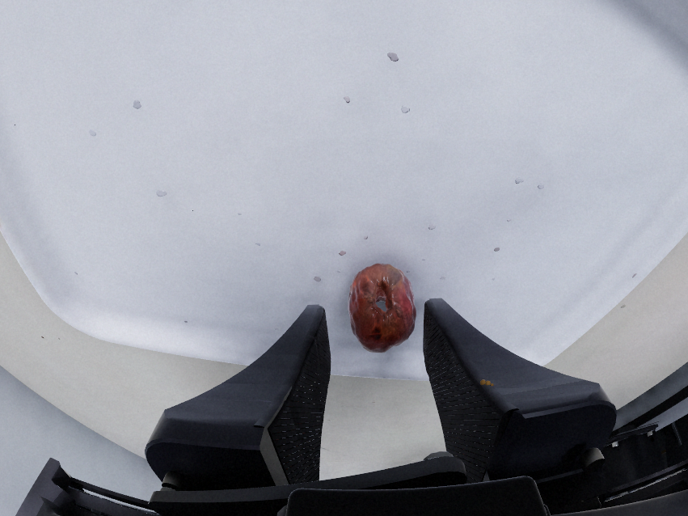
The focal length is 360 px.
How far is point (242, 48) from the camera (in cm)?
6.4
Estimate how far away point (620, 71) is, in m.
0.064
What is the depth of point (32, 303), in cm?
14.5
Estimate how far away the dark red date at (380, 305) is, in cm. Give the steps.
Real span ≈ 2.8 cm
Edge pixels: (374, 263), (388, 350)
Span in the image = sqrt((388 - 374)^2 + (350 - 263)^2) = 88 px
Depth = focal length * real span / span in the image = 360 * 2.8 / 88 = 11.5 cm
